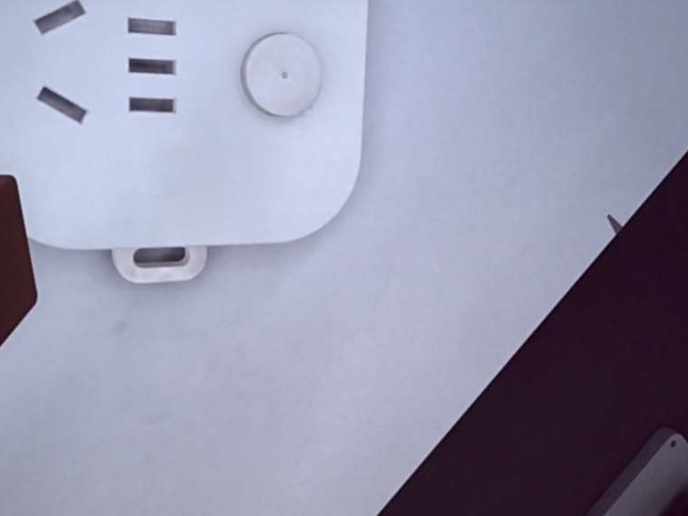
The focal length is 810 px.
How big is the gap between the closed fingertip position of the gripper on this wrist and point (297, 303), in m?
0.105

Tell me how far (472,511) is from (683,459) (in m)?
0.211

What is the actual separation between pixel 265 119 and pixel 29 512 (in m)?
0.100

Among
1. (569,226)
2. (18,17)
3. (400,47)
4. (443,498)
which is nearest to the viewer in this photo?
(18,17)

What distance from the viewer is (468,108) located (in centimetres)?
19.5

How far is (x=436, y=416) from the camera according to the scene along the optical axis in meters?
0.211

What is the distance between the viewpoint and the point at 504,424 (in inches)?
25.31

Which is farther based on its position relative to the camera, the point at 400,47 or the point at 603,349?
the point at 603,349

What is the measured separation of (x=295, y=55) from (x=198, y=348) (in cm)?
7.3

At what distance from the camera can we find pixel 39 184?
133 millimetres

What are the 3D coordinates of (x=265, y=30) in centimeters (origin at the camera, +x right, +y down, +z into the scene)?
(-1.4, -4.0, 14.1)

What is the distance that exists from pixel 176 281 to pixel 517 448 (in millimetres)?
531

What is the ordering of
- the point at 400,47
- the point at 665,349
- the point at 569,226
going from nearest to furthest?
the point at 400,47, the point at 569,226, the point at 665,349

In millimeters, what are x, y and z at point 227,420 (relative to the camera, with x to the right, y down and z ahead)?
(-27, 38, 188)

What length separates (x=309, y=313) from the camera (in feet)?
0.624

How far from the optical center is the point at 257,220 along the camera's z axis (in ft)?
0.486

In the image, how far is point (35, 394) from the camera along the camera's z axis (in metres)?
0.171

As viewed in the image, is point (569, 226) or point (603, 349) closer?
point (569, 226)

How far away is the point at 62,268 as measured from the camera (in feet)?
0.548

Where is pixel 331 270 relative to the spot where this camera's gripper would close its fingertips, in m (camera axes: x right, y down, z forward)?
(-0.006, 0.004, 0.104)

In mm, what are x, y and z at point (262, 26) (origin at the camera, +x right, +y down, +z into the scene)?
(-14, -40, 141)

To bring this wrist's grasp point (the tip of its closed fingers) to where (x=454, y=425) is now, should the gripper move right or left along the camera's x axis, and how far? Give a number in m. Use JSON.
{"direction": "right", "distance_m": 0.083}

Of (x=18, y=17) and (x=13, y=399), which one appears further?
(x=13, y=399)

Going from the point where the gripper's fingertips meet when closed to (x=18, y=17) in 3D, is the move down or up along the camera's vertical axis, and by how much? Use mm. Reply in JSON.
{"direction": "up", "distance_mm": 36}

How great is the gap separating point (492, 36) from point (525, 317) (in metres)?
0.074

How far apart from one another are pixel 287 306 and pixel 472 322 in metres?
0.051

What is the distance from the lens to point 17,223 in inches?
3.33
